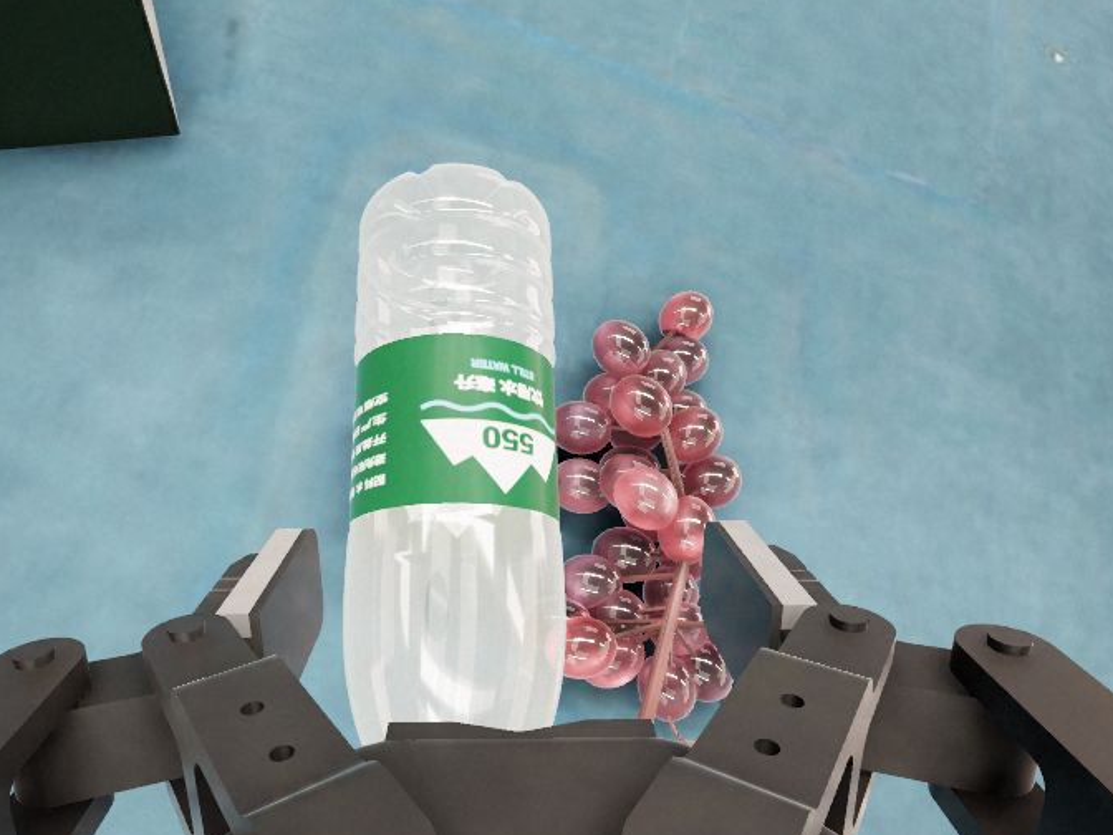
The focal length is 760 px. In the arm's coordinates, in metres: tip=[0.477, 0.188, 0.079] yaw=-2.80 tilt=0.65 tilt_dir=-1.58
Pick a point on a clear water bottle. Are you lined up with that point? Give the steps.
Clear water bottle: pixel (481, 330)
Spot straight below the gripper: (468, 590)
Offset right in the image ~ 0.005 m
Offset up in the image ~ 0.075 m
Image right, in the arm's axes = (cos(yaw), sin(yaw)) = (cos(-2.80), sin(-2.80)) = (-0.942, -0.335)
Image up, in the arm's axes = (-sin(yaw), cos(yaw)) = (0.335, -0.942)
Move = offset right * image right + offset up * image up = 0.005 * (-0.942, -0.335) + 0.075 * (0.335, -0.942) = (0.020, -0.072) m
New position = tip + move = (0.477, 0.188) + (0.020, -0.072) = (0.497, 0.116) m
Length of the move = sqrt(0.020**2 + (-0.072)**2) = 0.075 m
Lined up (within 0.02 m)? 0.075 >= 0.02, so no
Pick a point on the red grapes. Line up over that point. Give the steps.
Red grapes: pixel (691, 668)
Spot straight below the gripper: (468, 590)
Offset right in the image ~ 0.085 m
Offset up in the image ~ -0.018 m
Image right, in the arm's axes = (cos(yaw), sin(yaw)) = (cos(-2.80), sin(-2.80)) = (-0.942, -0.335)
Image up, in the arm's axes = (-sin(yaw), cos(yaw)) = (0.335, -0.942)
Move = offset right * image right + offset up * image up = 0.085 * (-0.942, -0.335) + (-0.018) * (0.335, -0.942) = (-0.086, -0.012) m
New position = tip + move = (0.477, 0.188) + (-0.086, -0.012) = (0.391, 0.176) m
Length of the move = sqrt((-0.086)**2 + (-0.012)**2) = 0.087 m
Lined up before moving (within 0.02 m)? 0.087 >= 0.02, so no
